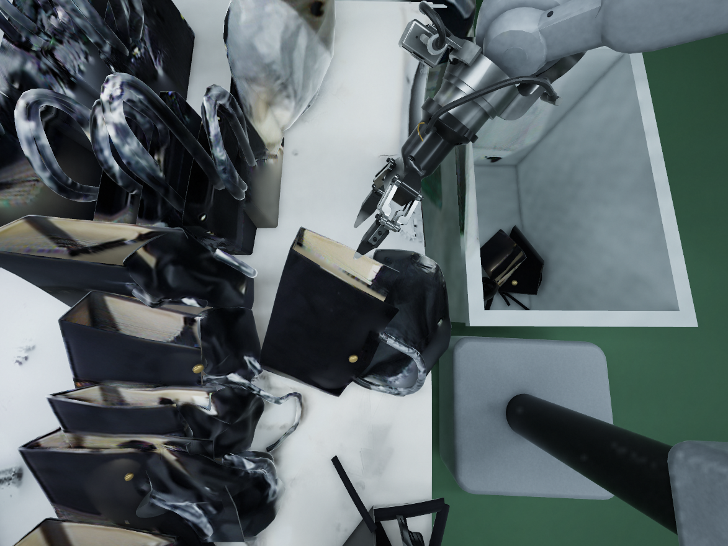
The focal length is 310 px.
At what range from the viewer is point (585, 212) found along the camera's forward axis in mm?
1007

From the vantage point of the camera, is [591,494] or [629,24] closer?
[629,24]

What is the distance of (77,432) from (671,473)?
2.871 feet

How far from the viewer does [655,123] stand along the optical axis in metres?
0.81

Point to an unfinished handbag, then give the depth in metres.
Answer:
[108,427], 0.438 metres

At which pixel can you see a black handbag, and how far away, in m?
[322,347], 0.488 m

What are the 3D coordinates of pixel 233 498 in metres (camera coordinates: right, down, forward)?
(-0.187, 0.321, 0.447)

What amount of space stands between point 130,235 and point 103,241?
1.95 inches

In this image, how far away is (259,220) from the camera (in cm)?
60.0

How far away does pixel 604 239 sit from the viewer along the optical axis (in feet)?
3.05

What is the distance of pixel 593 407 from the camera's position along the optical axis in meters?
1.02

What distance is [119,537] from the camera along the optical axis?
1.408 feet

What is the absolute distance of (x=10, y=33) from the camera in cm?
45.7

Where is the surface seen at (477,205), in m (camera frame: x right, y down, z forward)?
(0.510, -0.304, 1.403)

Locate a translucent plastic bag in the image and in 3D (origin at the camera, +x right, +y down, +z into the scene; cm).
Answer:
[275,48], at (-15.5, -39.3, 53.8)

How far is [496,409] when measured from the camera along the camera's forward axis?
101.6cm

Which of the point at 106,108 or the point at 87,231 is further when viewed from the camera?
the point at 87,231

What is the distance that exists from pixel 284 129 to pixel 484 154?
3.304 ft

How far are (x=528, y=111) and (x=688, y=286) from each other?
72.0 cm

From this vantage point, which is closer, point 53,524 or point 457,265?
point 53,524
